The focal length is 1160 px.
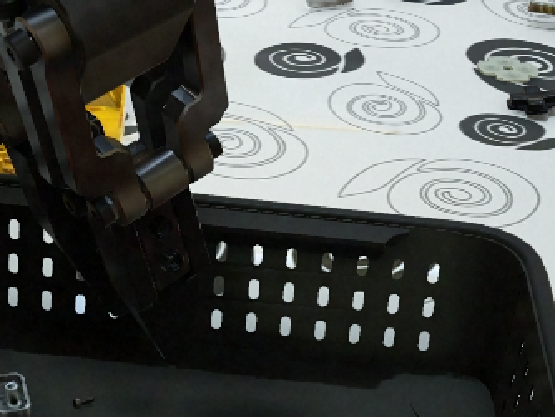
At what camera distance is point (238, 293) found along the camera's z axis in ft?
1.289

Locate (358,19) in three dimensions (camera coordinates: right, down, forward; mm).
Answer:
(49, -115, 710)

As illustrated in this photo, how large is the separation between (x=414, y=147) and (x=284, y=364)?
0.644 feet

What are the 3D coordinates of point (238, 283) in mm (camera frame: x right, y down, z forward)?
(-13, 25, 392)

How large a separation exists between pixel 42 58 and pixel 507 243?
0.218 m

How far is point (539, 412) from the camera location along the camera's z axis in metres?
0.321

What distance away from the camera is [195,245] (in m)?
0.262

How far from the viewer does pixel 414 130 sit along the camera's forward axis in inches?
22.68

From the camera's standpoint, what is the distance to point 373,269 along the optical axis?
1.272 feet

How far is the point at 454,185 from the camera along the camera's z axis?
0.528 meters

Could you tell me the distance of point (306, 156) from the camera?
0.542 metres

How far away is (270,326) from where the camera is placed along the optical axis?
396mm

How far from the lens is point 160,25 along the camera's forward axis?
0.205m

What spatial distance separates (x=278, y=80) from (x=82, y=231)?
1.119 feet

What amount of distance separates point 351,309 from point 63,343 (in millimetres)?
99

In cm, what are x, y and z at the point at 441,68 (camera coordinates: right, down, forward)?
(9.1, -7.7, 64.9)
